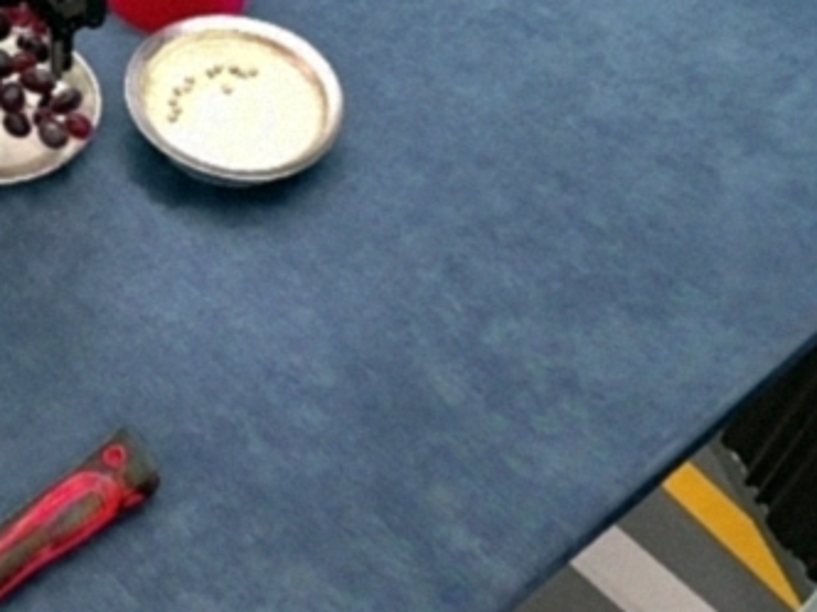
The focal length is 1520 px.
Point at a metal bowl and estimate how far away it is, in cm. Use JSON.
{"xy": [185, 30], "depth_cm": 97.9}
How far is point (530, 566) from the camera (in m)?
0.805
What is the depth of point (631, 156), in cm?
99.1
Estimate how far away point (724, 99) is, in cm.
102.7
